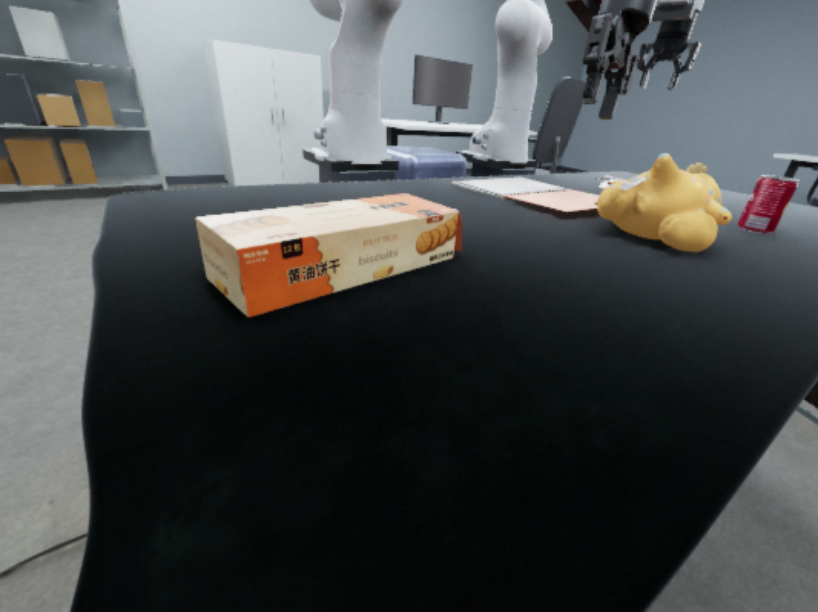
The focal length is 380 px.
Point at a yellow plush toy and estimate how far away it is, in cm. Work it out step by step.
Location: (645, 197)
Edge pixels: (653, 239), (677, 167)
Apparent size = √((677 − 653)² + (239 − 167)²) = 76 px
Actual size ≈ 9.7 cm
Distance from the camera = focal length × actual size ÷ apparent size = 380 × 9.7 ÷ 76 = 48.5 cm
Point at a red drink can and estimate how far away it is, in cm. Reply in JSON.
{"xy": [761, 206], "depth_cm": 62.2}
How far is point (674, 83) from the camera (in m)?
1.00
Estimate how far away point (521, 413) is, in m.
0.21
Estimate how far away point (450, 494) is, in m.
0.16
